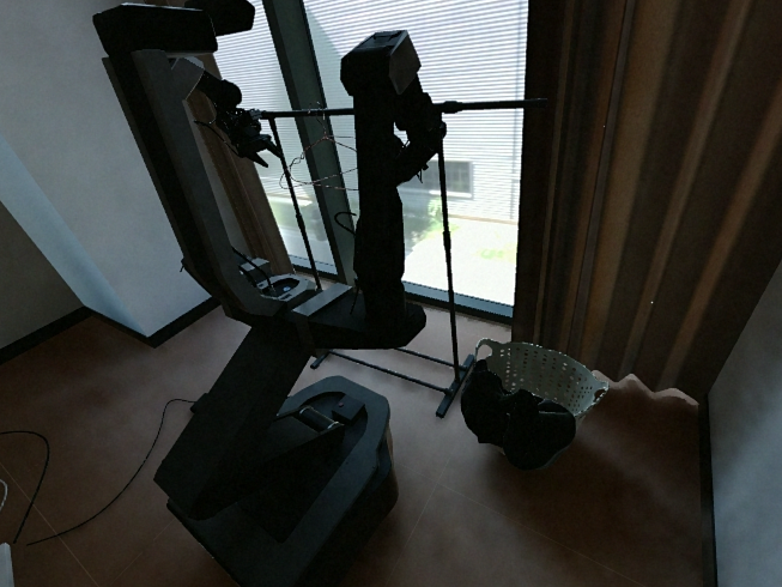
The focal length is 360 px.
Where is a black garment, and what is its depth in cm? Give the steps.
Position in the image: (531, 439)
Edge pixels: (532, 393), (543, 468)
Apparent span = √((543 - 532)² + (468 - 393)²) = 76 px
True span ≈ 21.1 cm
Depth = focal length · true span / apparent span = 360 · 21.1 / 76 = 99.9 cm
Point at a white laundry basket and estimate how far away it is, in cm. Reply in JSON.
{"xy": [495, 362], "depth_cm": 138.9}
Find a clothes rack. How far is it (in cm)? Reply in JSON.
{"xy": [447, 242], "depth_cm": 119.9}
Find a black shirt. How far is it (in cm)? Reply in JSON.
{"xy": [476, 418], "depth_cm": 118.2}
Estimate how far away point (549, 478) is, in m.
1.240
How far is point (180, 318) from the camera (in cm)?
216.3
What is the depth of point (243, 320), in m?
0.928
